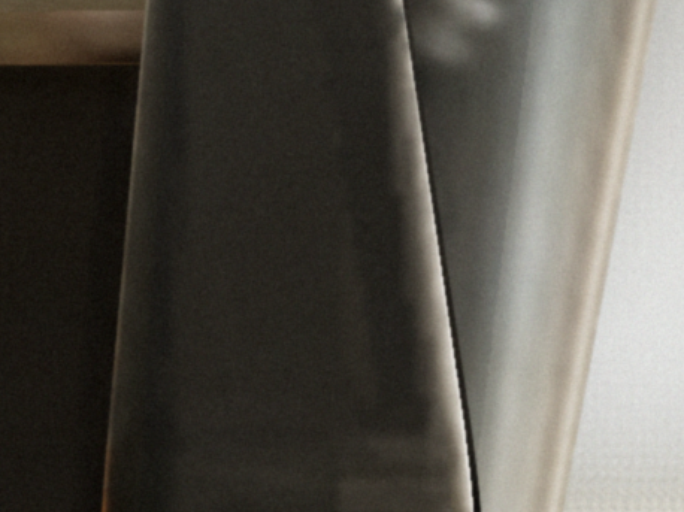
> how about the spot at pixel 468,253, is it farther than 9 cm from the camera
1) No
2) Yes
2)
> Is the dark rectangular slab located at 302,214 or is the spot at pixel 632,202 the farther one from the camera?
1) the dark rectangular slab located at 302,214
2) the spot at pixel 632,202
2)
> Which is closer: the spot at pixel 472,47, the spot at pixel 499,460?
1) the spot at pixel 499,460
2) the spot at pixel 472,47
2)
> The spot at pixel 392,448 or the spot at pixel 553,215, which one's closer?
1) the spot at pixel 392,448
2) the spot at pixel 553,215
1)
